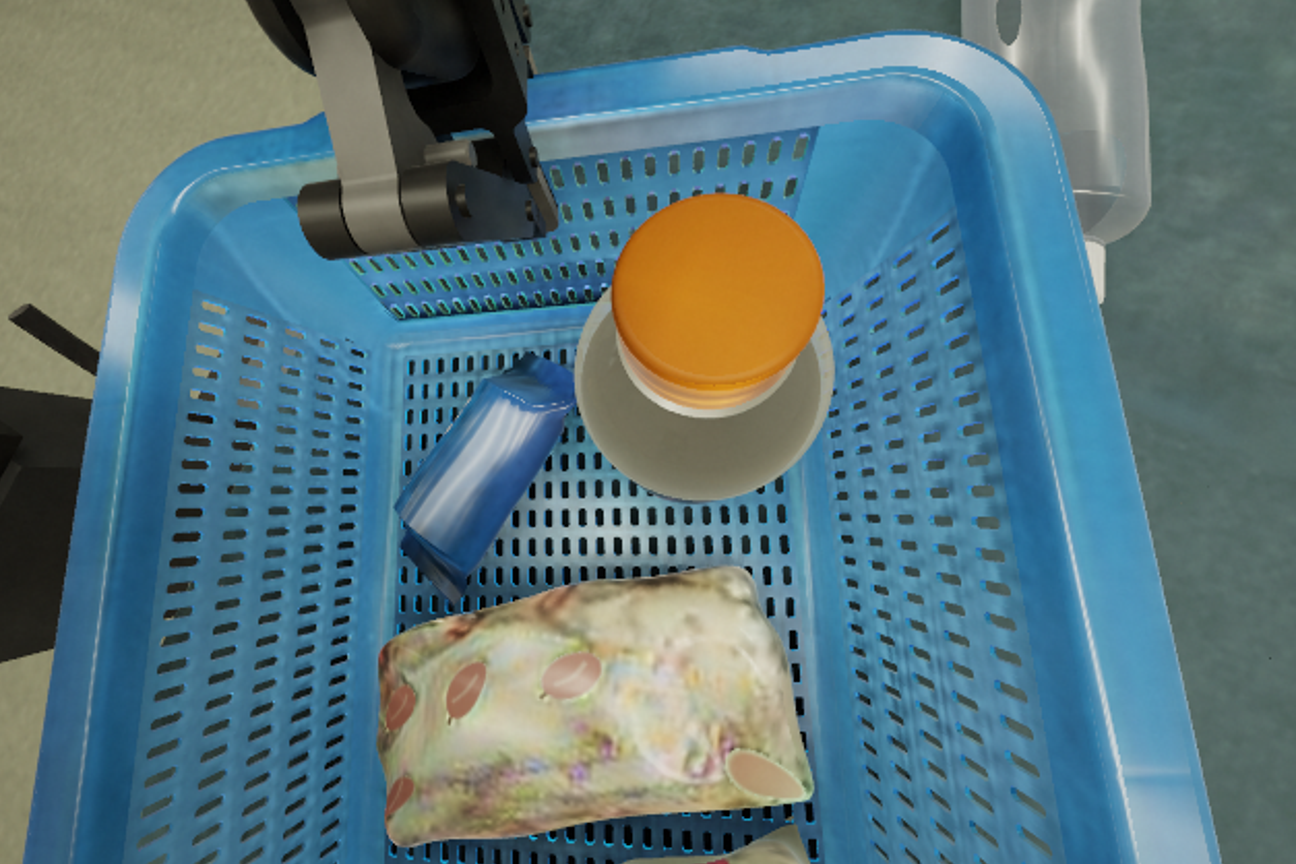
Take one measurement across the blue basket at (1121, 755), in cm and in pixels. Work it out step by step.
True span ≈ 26.5 cm
Endpoints: (74, 513), (1146, 513)
Span in pixels = 1146 - 74 = 1072 px
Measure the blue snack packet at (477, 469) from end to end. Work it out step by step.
True span ≈ 10.6 cm
Endpoints: (417, 566), (546, 359)
Span in pixels = sqrt((546 - 417)^2 + (566 - 359)^2) = 244 px
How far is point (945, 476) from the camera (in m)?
0.143
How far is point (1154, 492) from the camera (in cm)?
19.6
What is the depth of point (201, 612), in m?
0.170
